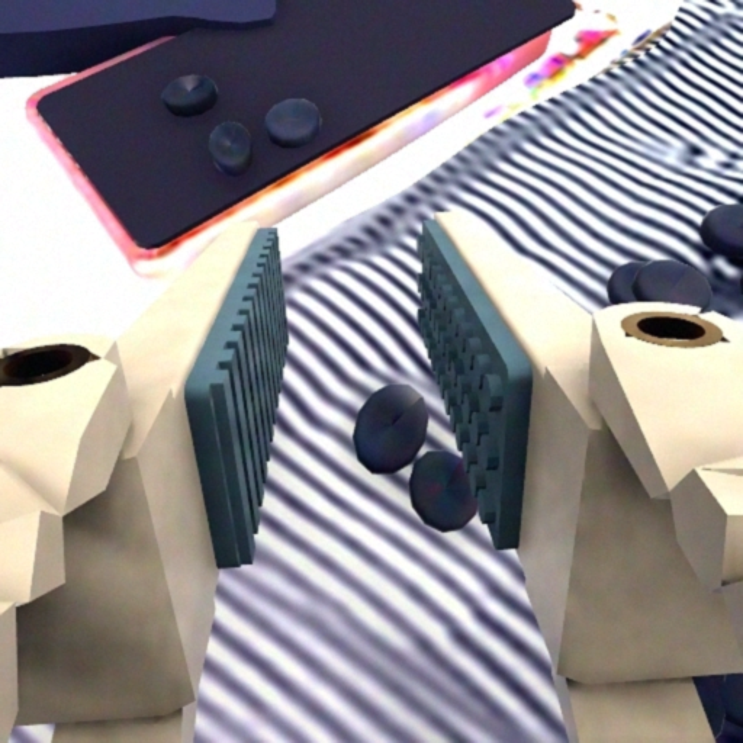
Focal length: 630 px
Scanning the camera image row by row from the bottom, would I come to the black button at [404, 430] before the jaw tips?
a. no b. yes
b.
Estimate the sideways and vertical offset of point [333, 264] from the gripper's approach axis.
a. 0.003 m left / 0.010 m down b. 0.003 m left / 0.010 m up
a.
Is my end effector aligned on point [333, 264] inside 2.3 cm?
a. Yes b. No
a.
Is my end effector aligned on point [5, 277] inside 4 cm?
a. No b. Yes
a.
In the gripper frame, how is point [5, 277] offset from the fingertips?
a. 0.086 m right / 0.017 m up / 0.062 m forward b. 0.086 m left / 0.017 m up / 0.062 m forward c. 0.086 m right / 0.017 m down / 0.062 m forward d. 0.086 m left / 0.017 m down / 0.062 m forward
d.
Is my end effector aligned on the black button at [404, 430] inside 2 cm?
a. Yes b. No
b.
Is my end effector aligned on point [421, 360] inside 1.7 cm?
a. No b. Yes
a.
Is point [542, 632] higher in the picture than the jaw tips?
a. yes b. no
b.
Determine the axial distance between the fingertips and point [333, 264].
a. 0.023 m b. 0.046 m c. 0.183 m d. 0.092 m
b.
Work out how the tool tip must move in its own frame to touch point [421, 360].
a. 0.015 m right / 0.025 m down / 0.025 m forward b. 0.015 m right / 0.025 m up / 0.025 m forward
a.
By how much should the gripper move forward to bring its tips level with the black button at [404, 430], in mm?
9 mm.
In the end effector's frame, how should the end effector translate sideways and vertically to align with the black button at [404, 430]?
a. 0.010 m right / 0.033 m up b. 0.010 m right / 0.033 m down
b.
